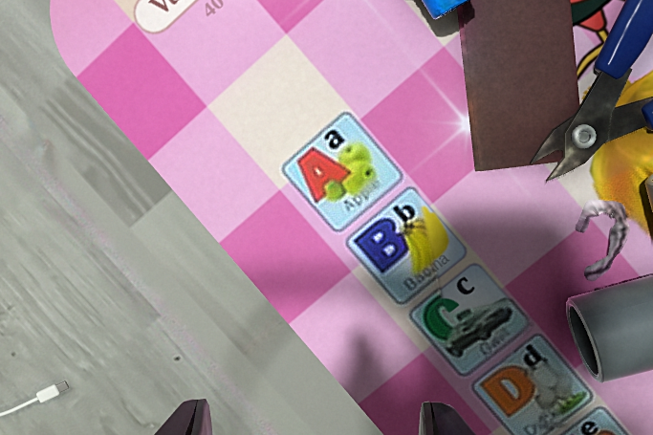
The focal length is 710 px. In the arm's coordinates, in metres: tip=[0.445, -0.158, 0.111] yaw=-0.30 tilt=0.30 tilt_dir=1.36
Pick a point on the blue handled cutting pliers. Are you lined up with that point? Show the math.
Blue handled cutting pliers: pixel (616, 53)
Going straight down, the gripper lands at: (326, 214)
Error right in the picture ~ 0.090 m
Error up in the picture ~ 0.052 m
Picture right, in the arm's axes = (cos(yaw), sin(yaw)) = (cos(-0.30), sin(-0.30)) = (0.955, -0.296)
Picture up, in the arm's axes = (-sin(yaw), cos(yaw)) = (0.296, 0.955)
Move = error right * picture right + error up * picture up = 0.090 * (0.955, -0.296) + 0.052 * (0.296, 0.955) = (0.101, 0.023) m
Target = tip + move = (0.445, -0.158) + (0.101, 0.023) = (0.546, -0.135) m
Distance to move = sqrt(0.101**2 + 0.023**2) = 0.104 m
Lined up (within 0.02 m)? 0.104 >= 0.02, so no
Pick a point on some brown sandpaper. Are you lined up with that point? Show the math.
Brown sandpaper: pixel (534, 76)
Going straight down, the gripper lands at: (326, 214)
Error right in the picture ~ 0.067 m
Error up in the picture ~ 0.045 m
Picture right, in the arm's axes = (cos(yaw), sin(yaw)) = (cos(-0.30), sin(-0.30)) = (0.955, -0.296)
Picture up, in the arm's axes = (-sin(yaw), cos(yaw)) = (0.296, 0.955)
Move = error right * picture right + error up * picture up = 0.067 * (0.955, -0.296) + 0.045 * (0.296, 0.955) = (0.077, 0.023) m
Target = tip + move = (0.445, -0.158) + (0.077, 0.023) = (0.522, -0.135) m
Distance to move = sqrt(0.077**2 + 0.023**2) = 0.080 m
Lined up (within 0.02 m)? 0.080 >= 0.02, so no
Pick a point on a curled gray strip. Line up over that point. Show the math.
Curled gray strip: pixel (619, 236)
Going straight down, the gripper lands at: (326, 214)
Error right in the picture ~ 0.095 m
Error up in the picture ~ -0.007 m
Picture right, in the arm's axes = (cos(yaw), sin(yaw)) = (cos(-0.30), sin(-0.30)) = (0.955, -0.296)
Picture up, in the arm's axes = (-sin(yaw), cos(yaw)) = (0.296, 0.955)
Move = error right * picture right + error up * picture up = 0.095 * (0.955, -0.296) + (-0.007) * (0.296, 0.955) = (0.089, -0.035) m
Target = tip + move = (0.445, -0.158) + (0.089, -0.035) = (0.534, -0.193) m
Distance to move = sqrt(0.089**2 + (-0.035)**2) = 0.096 m
Lined up already (within 0.02 m)? 0.096 >= 0.02, so no
